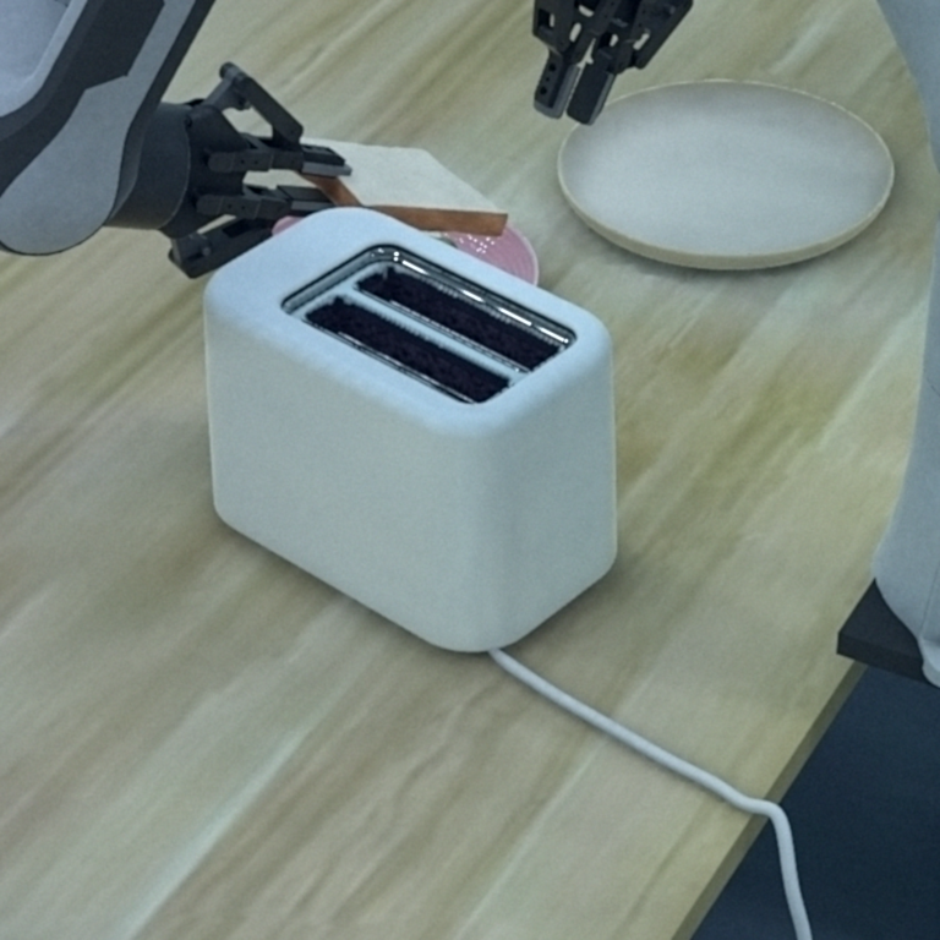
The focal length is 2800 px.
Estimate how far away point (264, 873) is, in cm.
140.4
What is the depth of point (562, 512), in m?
1.511
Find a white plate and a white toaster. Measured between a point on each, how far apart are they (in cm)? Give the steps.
White plate: pixel (717, 168), depth ≈ 191.8 cm
White toaster: pixel (373, 448), depth ≈ 148.1 cm
Difference in the image plane ≈ 29.5 cm
Depth difference = 191.8 − 148.1 = 43.7 cm
Distance = √(difference in the image plane² + depth difference²) = √(29.5² + 43.7²) = 52.7 cm
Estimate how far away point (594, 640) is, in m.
1.539
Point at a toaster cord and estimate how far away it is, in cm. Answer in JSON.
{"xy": [796, 907], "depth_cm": 142.7}
